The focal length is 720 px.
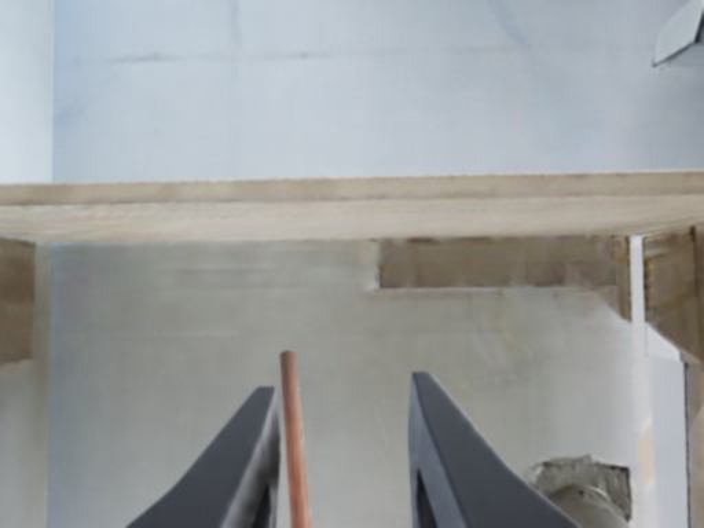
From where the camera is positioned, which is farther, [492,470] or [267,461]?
[267,461]

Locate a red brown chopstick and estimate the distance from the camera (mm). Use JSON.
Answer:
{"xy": [297, 466], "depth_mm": 198}

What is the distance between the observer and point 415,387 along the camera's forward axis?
104 millimetres

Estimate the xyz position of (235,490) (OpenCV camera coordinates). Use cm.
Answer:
(-1.3, 2.5, 8.0)

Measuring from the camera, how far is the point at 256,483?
0.301 ft

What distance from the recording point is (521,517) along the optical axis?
0.225ft

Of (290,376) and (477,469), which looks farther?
(290,376)

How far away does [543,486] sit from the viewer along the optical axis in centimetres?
35.1

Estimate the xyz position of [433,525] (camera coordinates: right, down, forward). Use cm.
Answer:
(1.1, 3.6, 10.0)

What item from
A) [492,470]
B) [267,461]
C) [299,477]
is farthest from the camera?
[299,477]

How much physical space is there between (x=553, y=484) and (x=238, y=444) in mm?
296

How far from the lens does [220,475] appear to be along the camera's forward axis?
0.083m

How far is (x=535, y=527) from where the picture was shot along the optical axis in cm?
6.7

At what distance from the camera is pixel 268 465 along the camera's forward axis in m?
0.102

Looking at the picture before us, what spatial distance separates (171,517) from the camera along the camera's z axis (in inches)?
2.90

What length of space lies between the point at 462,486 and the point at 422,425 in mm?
19
